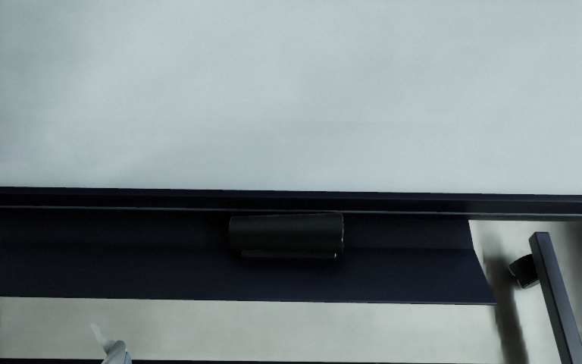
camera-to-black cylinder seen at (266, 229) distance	6 in
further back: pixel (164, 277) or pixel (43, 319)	pixel (43, 319)
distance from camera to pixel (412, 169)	6 in
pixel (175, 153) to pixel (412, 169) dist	3 in
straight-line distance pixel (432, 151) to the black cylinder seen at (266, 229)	2 in
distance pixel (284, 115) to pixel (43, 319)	33 in
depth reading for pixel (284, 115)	5 in
